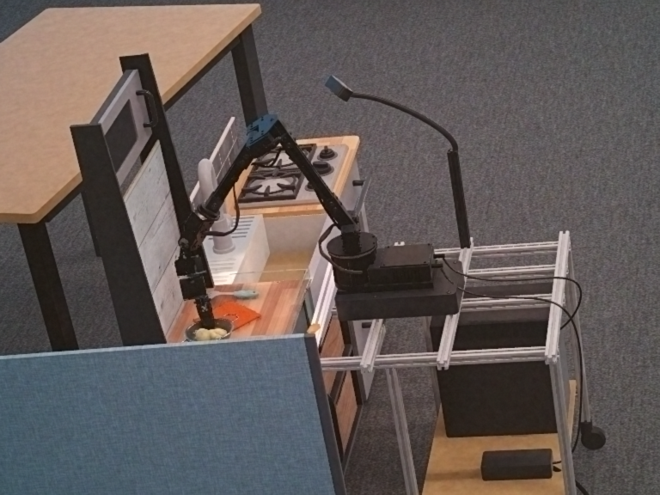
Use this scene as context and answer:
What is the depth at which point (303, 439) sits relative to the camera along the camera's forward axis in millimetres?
3295

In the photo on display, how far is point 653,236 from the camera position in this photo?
15.481ft

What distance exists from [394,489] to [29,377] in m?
0.943

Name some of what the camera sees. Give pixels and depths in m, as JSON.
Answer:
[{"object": "tap spout", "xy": [203, 170], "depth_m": 3.713}, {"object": "microwave door", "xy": [123, 141], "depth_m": 3.412}]

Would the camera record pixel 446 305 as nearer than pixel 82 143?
No

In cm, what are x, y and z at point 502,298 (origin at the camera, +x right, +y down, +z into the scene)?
(33.3, 9.9, 353.0)

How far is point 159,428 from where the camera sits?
3324mm

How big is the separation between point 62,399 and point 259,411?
0.364m

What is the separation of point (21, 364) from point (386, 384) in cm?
120.9

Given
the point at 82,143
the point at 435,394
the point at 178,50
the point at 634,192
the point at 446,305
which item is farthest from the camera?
the point at 634,192

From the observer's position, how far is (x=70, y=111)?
4200mm

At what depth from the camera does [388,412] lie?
416.9 cm

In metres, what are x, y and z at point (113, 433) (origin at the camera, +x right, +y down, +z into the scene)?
(-0.397, 0.340, 3.343)

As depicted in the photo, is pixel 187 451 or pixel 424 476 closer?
pixel 187 451

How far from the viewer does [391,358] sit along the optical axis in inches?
133.55

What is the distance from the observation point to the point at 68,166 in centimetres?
391.2

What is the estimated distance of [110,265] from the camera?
3.346 m

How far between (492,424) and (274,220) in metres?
0.685
